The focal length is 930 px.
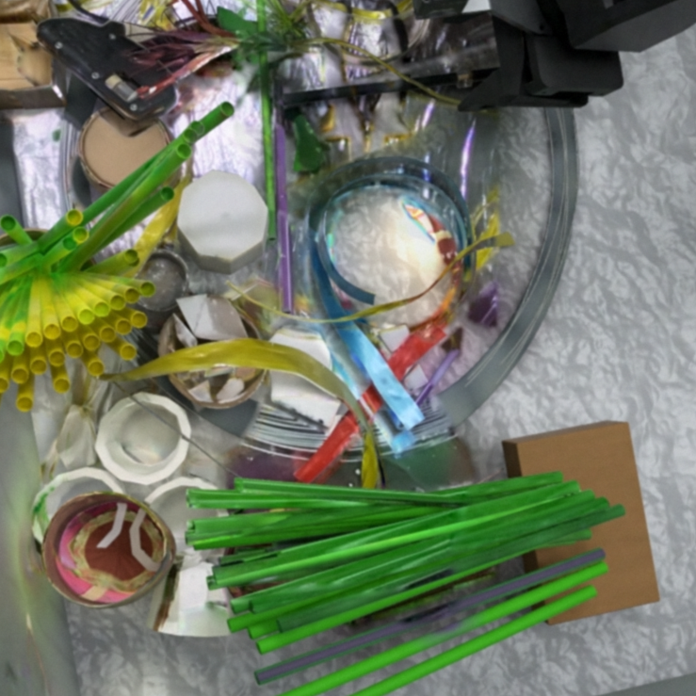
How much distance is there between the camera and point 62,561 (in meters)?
0.545

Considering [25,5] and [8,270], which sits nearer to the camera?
[8,270]

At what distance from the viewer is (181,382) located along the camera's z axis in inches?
23.12

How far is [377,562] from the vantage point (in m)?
0.494

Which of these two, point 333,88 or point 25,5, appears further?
point 333,88

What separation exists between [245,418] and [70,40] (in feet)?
0.833

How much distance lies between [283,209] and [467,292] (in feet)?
0.437

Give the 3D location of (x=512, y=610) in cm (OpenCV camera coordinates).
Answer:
(9.6, 15.3, 54.0)

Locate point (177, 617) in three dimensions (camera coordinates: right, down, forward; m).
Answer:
(-0.101, 0.159, 0.553)

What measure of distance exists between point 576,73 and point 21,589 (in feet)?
1.353

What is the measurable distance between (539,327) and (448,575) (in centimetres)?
20.4

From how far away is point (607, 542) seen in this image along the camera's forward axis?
1.982ft

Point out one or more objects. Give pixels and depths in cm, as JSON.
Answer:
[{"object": "thin black rod", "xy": [378, 88], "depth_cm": 63.0}, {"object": "white cup", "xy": [137, 460], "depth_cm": 60.4}]

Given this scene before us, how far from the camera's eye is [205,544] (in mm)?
511

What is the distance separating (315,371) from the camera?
598 millimetres

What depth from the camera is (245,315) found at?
0.617 m

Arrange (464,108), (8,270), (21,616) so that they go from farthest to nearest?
(464,108), (21,616), (8,270)

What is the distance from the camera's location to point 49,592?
1.857ft
